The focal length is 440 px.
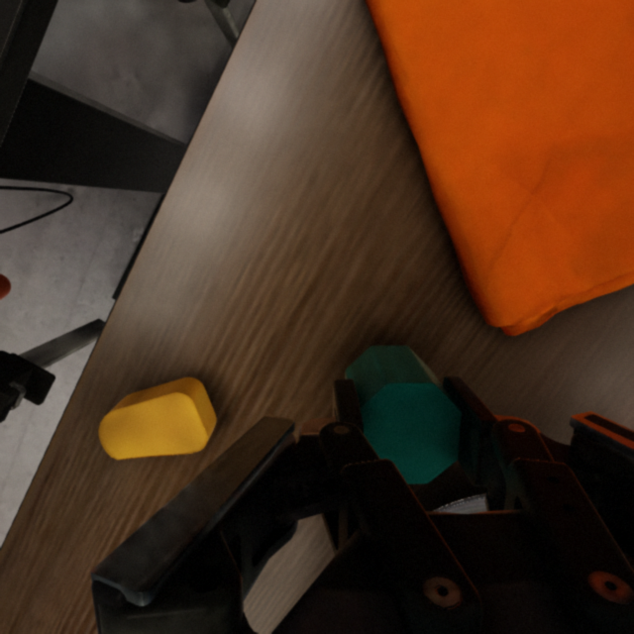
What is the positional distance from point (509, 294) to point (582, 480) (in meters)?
0.081

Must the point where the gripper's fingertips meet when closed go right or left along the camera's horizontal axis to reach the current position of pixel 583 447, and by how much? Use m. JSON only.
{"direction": "right", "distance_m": 0.038}

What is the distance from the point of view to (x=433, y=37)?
0.503 feet

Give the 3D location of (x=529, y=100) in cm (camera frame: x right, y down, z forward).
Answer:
(7.7, -7.8, 15.8)

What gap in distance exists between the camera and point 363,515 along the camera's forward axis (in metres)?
0.084

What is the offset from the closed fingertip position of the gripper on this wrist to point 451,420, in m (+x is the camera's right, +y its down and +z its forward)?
(0.014, 0.003, -0.022)

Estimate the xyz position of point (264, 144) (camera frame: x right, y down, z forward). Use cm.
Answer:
(-2.1, -7.0, 17.7)

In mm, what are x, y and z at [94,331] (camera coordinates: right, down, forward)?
(-194, 13, 384)

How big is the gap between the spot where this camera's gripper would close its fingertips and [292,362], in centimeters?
5.3

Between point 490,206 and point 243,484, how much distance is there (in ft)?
0.445

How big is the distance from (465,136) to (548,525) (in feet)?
0.437

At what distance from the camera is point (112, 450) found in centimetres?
18.4

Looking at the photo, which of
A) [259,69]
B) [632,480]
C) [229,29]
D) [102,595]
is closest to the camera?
[102,595]

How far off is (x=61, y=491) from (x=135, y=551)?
6.98 inches

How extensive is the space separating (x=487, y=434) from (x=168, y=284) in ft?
0.456

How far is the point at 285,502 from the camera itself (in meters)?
0.113

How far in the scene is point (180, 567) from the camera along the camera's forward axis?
2.92 inches

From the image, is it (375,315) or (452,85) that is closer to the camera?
(452,85)

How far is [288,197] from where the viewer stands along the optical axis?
0.596 ft

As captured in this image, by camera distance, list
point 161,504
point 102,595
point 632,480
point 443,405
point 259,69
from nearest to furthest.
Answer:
point 102,595 < point 632,480 < point 443,405 < point 259,69 < point 161,504

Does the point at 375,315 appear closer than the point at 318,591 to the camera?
No

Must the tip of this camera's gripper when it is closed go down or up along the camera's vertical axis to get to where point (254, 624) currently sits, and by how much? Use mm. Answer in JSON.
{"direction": "down", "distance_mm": 133}

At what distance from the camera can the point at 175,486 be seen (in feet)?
0.704

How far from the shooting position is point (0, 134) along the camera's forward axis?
0.183m

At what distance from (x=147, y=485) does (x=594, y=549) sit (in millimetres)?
197

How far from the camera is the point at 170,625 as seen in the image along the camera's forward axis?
6.7 centimetres
